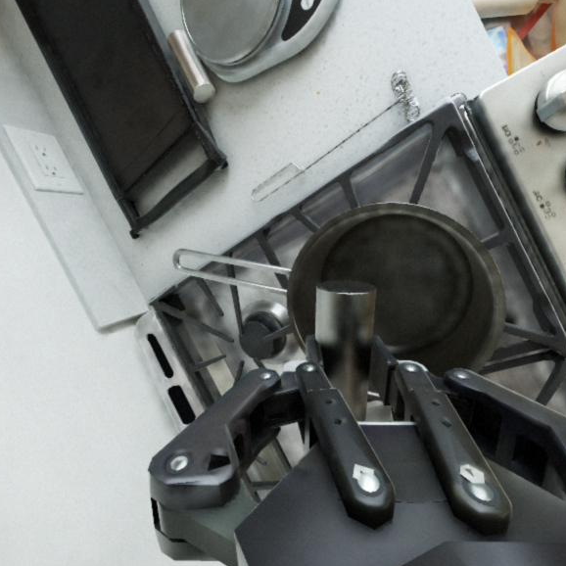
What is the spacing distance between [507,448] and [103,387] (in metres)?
0.543

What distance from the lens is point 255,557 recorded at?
2.14 inches

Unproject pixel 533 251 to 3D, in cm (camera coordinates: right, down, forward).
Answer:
(26.1, -3.2, 29.1)

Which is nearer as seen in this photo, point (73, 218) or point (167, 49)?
point (167, 49)

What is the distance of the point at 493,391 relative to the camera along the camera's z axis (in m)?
0.102

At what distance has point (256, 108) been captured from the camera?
1.323 ft

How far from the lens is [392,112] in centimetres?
33.5

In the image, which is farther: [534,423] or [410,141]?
[410,141]

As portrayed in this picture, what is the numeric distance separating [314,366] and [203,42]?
0.439 m

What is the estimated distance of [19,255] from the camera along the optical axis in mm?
458

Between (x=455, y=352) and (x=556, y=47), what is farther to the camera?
(x=556, y=47)

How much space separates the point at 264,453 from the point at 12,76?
0.870 m

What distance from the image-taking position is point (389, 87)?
1.088 ft

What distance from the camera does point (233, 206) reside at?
0.449 metres

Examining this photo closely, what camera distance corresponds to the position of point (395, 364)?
127mm

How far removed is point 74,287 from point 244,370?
0.332 m

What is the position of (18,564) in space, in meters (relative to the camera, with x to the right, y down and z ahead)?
(-0.307, 0.327, 0.320)
